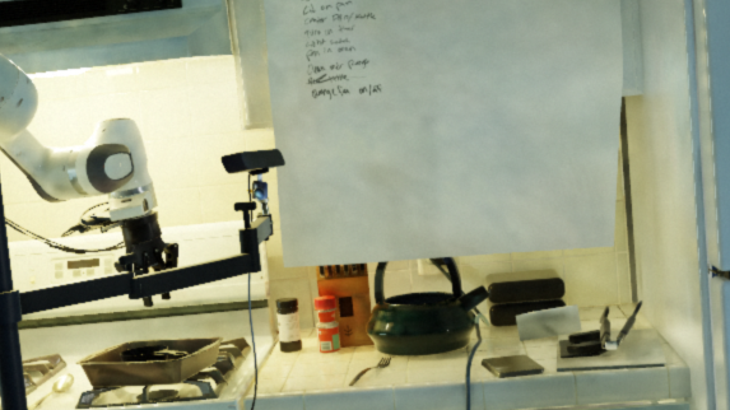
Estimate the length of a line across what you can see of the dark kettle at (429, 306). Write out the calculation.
True size ~ 19.6 cm
Opposite edges: (373, 306), (475, 306)
Size in the image = 475 - 373 = 102 px
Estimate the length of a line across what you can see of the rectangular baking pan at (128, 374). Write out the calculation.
True size ~ 25.4 cm
Opposite edges: (81, 365), (216, 359)
Size in the image = sqrt((216 - 81)**2 + (365 - 359)**2) = 135 px
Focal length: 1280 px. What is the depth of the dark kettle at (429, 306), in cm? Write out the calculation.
Distance from the camera = focal length * true size / size in the image = 1280 * 19.6 / 102 = 246.0 cm
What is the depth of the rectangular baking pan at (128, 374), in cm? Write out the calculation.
Distance from the camera = focal length * true size / size in the image = 1280 * 25.4 / 135 = 240.8 cm
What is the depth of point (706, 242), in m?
1.994
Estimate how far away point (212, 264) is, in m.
1.849
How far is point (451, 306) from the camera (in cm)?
244.1
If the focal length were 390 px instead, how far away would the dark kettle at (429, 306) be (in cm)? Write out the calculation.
Distance from the camera = focal length * true size / size in the image = 390 * 19.6 / 102 = 74.9 cm
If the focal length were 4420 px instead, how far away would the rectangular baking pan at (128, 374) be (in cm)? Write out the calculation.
Distance from the camera = focal length * true size / size in the image = 4420 * 25.4 / 135 = 831.6 cm
